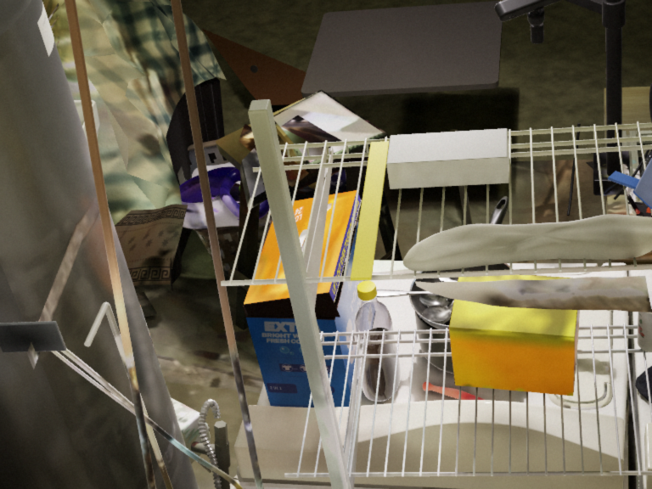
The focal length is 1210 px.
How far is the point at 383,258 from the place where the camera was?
3559 millimetres

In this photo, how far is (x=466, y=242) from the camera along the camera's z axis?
1476 mm

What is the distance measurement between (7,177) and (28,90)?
0.121 meters

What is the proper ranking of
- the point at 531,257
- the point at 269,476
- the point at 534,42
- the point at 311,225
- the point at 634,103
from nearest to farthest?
the point at 531,257, the point at 311,225, the point at 269,476, the point at 534,42, the point at 634,103

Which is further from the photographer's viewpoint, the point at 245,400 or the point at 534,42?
the point at 534,42

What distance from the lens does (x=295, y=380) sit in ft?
7.278

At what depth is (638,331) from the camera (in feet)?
5.969

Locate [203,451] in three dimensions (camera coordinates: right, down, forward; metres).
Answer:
(-0.245, 0.413, 2.405)

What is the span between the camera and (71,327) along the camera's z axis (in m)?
1.798

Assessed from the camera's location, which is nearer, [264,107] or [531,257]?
[264,107]

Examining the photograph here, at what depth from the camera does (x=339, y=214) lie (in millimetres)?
2230

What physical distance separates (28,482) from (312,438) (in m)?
0.497

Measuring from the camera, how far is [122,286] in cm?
192.0

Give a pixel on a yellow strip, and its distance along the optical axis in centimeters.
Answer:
(370,209), 157.5 centimeters

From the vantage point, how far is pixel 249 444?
1.710 metres

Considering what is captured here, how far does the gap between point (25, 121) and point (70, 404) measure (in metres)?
0.472

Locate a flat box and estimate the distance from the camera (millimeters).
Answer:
(461,160), 1568 millimeters

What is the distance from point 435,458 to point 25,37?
971mm

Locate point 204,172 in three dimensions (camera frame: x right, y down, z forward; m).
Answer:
(-0.143, -0.084, 1.416)
